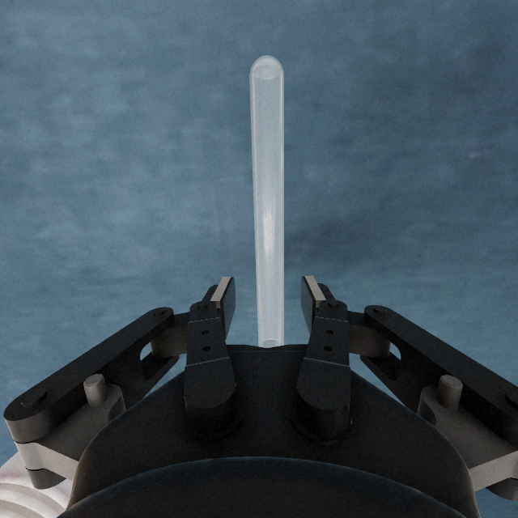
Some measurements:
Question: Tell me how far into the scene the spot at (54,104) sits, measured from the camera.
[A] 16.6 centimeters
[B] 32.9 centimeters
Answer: [A] 16.6 centimeters

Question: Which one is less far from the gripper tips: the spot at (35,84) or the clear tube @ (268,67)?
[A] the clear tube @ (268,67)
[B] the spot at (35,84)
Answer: [A] the clear tube @ (268,67)

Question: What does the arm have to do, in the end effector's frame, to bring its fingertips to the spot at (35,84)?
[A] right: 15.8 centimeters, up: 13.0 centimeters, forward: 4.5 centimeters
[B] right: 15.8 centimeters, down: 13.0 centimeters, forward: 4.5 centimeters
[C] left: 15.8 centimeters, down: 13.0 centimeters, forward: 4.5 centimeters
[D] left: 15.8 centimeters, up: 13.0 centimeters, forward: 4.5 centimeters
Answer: [D] left: 15.8 centimeters, up: 13.0 centimeters, forward: 4.5 centimeters

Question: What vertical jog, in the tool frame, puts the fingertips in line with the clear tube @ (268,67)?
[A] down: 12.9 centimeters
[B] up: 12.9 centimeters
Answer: [B] up: 12.9 centimeters

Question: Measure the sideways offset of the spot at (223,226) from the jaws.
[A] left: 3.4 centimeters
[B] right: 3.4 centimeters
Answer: [A] left: 3.4 centimeters

